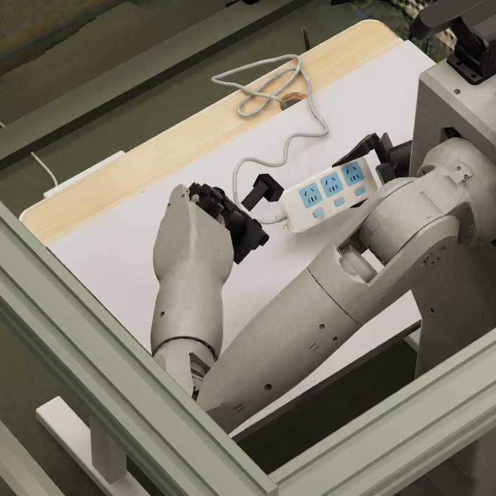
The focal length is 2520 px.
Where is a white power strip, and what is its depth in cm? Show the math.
Pixel: (338, 181)
Edge pixels: (277, 219), (370, 171)
Size in the image = sqrt((370 - 277)^2 + (219 - 171)^2) = 105 px
Actual size ≈ 18.2 cm
Distance = focal length * actual size / size in the image = 2520 * 18.2 / 105 = 436.8 cm
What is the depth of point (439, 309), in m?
3.83
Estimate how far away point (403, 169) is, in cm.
417.5
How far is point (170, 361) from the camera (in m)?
3.58
